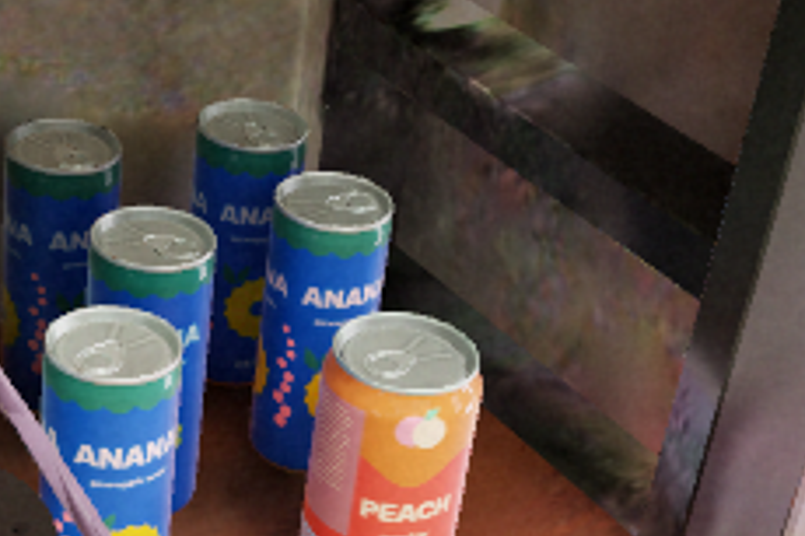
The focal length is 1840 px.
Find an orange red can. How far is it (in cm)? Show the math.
Position in the image: (383, 495)
Opposite edges: (312, 445), (465, 474)
Size in the image = sqrt((465 - 312)**2 + (474 - 445)**2) = 156 px
Actual size ~ 6.3 cm
Depth = focal length * actual size / size in the image = 1840 * 6.3 / 156 = 74.3 cm
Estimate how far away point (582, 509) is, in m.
0.859
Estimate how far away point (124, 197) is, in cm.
98.0
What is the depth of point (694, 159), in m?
0.819
